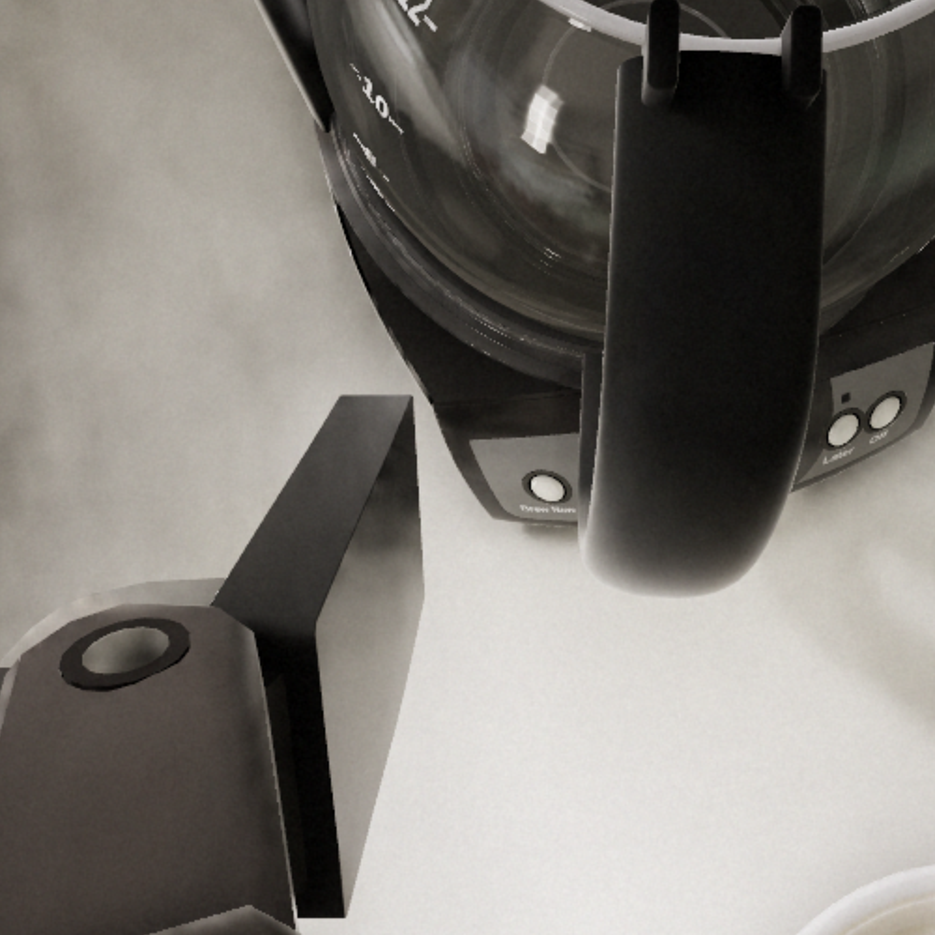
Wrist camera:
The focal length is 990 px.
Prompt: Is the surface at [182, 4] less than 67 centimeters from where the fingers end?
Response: yes

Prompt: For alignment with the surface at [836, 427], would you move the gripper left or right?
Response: right

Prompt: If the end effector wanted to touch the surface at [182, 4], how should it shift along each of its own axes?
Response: left by 13.9 centimeters, up by 5.4 centimeters and forward by 26.2 centimeters

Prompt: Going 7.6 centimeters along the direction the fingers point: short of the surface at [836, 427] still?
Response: yes

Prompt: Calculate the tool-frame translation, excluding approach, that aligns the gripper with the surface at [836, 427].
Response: right by 6.5 centimeters and down by 6.1 centimeters

